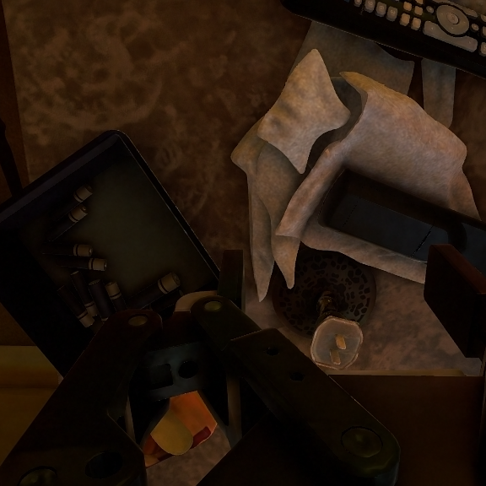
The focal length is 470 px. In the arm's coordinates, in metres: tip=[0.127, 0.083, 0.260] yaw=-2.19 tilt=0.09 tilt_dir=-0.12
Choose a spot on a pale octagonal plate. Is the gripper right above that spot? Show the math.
Pale octagonal plate: pixel (342, 337)
Going straight down, the gripper lands at: (301, 176)
Error right in the picture ≈ 0.030 m
Error up in the picture ≈ -0.110 m
Picture right, in the arm's axes = (cos(yaw), sin(yaw)) = (cos(-2.19), sin(-2.19)) = (-0.580, -0.814)
Picture up, in the arm's axes = (-sin(yaw), cos(yaw)) = (0.814, -0.580)
Move = error right × picture right + error up × picture up = 0.030 × (-0.580, -0.814) + (-0.110) × (0.814, -0.580) = (-0.107, 0.039) m
Goal = tip + move = (0.127, 0.083) + (-0.107, 0.039) = (0.020, 0.122) m
Length of the move = √((-0.107)² + 0.039²) = 0.114 m
Lined up (within 0.02 m)? 0.114 ≥ 0.02, so no
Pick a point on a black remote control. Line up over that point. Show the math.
Black remote control: pixel (468, 236)
Going straight down, the gripper lands at: (301, 176)
Error right in the picture ≈ 0.136 m
Error up in the picture ≈ -0.053 m
Picture right, in the arm's axes = (cos(yaw), sin(yaw)) = (cos(-2.19), sin(-2.19)) = (-0.580, -0.814)
Picture up, in the arm's axes = (-sin(yaw), cos(yaw)) = (0.814, -0.580)
Move = error right × picture right + error up × picture up = 0.136 × (-0.580, -0.814) + (-0.053) × (0.814, -0.580) = (-0.122, -0.080) m
Goal = tip + move = (0.127, 0.083) + (-0.122, -0.080) = (0.005, 0.003) m
Length of the move = √((-0.122)² + (-0.080)²) = 0.146 m
Already lined up (within 0.02 m)? 0.146 ≥ 0.02, so no
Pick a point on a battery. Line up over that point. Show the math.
Battery: pixel (139, 298)
Going straight down, the gripper lands at: (301, 176)
Error right in the picture ≈ -0.140 m
Error up in the picture ≈ -0.113 m
Picture right, in the arm's axes = (cos(yaw), sin(yaw)) = (cos(-2.19), sin(-2.19)) = (-0.580, -0.814)
Picture up, in the arm's axes = (-sin(yaw), cos(yaw)) = (0.814, -0.580)
Move = error right × picture right + error up × picture up = -0.140 × (-0.580, -0.814) + (-0.113) × (0.814, -0.580) = (-0.011, 0.179) m
Goal = tip + move = (0.127, 0.083) + (-0.011, 0.179) = (0.116, 0.262) m
Length of the move = √((-0.011)² + 0.179²) = 0.179 m
Already lined up (within 0.02 m)? 0.179 ≥ 0.02, so no
